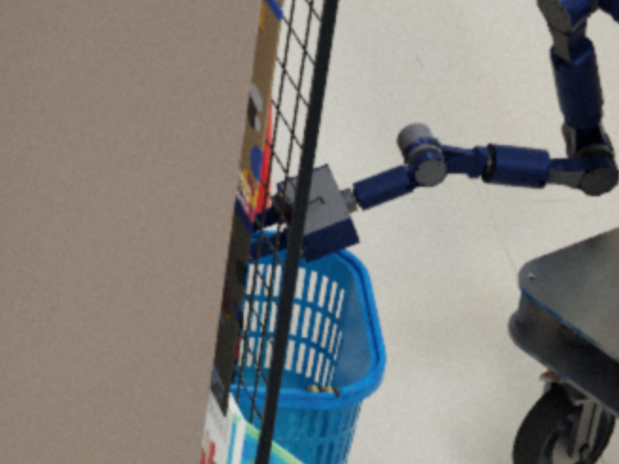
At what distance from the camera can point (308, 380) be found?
4360 mm

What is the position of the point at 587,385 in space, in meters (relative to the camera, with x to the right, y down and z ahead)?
(0.391, 0.216, 4.015)

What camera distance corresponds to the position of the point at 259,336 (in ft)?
14.242

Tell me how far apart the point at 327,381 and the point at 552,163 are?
18.74 inches

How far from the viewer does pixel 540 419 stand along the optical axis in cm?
414.5

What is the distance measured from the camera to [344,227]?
4070 mm

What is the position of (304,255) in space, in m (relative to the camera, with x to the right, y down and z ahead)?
(-0.007, 0.034, 4.082)

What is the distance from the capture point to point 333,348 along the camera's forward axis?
4.299 m

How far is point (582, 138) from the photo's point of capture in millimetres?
4262

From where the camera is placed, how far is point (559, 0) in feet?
13.207

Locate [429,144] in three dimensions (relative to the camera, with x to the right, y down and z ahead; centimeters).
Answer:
(17.4, -12.7, 415.1)

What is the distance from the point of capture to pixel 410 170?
13.540ft

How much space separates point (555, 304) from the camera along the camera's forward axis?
402.9cm
